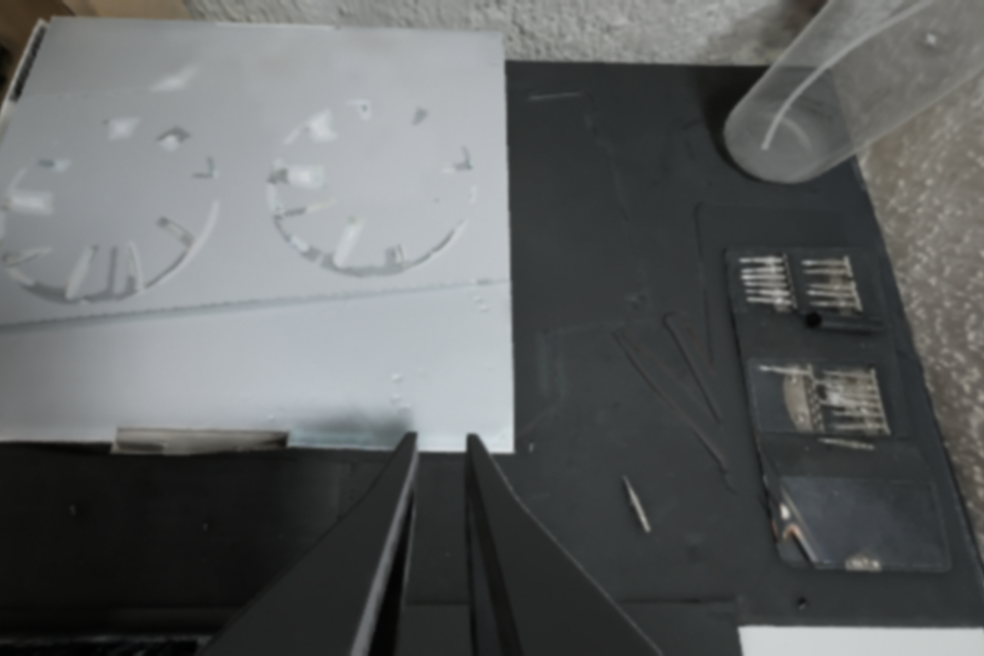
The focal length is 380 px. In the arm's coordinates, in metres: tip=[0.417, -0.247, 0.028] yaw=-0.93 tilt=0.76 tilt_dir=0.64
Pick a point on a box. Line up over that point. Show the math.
Box: pixel (338, 175)
Going straight down, the gripper lands at: (442, 445)
Offset right in the image ≈ -0.051 m
Offset up in the image ≈ 0.113 m
Image right, in the arm's axes = (cos(yaw), sin(yaw)) = (cos(-0.93), sin(-0.93)) = (0.598, -0.802)
Image up, in the arm's axes = (-sin(yaw), cos(yaw)) = (0.802, 0.598)
Move = offset right × image right + offset up × image up = -0.051 × (0.598, -0.802) + 0.113 × (0.802, 0.598) = (0.060, 0.108) m
Target = tip + move = (0.417, -0.247) + (0.060, 0.108) = (0.477, -0.139) m
Distance to move = √(0.060² + 0.108²) = 0.124 m
Already lined up (within 0.02 m)? 0.124 ≥ 0.02, so no
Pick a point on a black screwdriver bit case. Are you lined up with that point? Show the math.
Black screwdriver bit case: pixel (881, 516)
Going straight down, the gripper lands at: (442, 445)
Offset right in the image ≈ 0.258 m
Offset up in the image ≈ -0.037 m
Image right, in the arm's axes = (cos(yaw), sin(yaw)) = (cos(-0.93), sin(-0.93)) = (0.598, -0.802)
Image up, in the arm's axes = (-sin(yaw), cos(yaw)) = (0.802, 0.598)
Move = offset right × image right + offset up × image up = 0.258 × (0.598, -0.802) + (-0.037) × (0.802, 0.598) = (0.125, -0.229) m
Target = tip + move = (0.417, -0.247) + (0.125, -0.229) = (0.542, -0.476) m
Distance to move = √(0.125² + (-0.229)²) = 0.261 m
Lined up (within 0.02 m)? 0.261 ≥ 0.02, so no
